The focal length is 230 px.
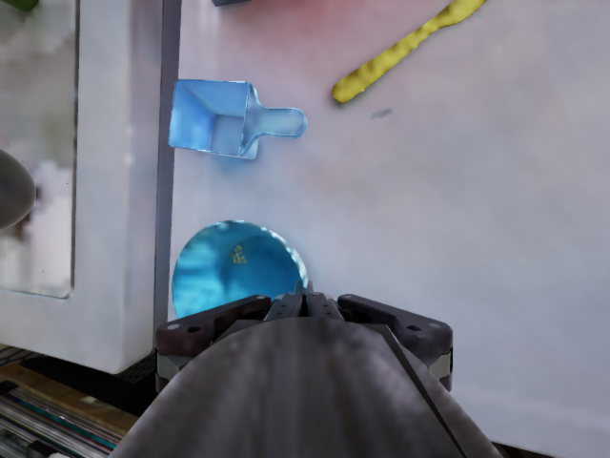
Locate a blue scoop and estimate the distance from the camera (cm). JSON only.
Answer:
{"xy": [237, 95], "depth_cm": 20.6}

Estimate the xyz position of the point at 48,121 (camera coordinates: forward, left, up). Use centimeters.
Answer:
(30.0, 33.6, 14.0)

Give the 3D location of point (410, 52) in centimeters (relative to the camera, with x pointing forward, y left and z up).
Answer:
(19.7, -9.1, 15.2)

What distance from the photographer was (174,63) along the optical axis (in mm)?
326

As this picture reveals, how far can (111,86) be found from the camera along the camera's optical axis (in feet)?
0.90

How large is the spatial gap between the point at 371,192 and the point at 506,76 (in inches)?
5.31

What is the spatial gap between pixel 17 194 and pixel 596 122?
560 mm

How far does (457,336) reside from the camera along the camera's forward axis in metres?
0.19

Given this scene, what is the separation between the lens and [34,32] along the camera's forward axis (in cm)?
30.3

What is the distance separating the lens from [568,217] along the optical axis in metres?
0.17

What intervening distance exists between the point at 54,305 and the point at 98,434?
263 millimetres

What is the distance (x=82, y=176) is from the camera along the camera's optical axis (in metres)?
0.29

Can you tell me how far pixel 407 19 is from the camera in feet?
0.65

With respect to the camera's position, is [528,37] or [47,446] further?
[47,446]

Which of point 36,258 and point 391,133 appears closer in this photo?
point 391,133

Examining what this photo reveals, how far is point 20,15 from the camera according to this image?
309mm

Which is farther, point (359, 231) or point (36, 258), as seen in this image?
point (36, 258)

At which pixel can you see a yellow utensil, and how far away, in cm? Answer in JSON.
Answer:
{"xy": [399, 51], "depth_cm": 19.7}

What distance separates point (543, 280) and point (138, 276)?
0.41 m
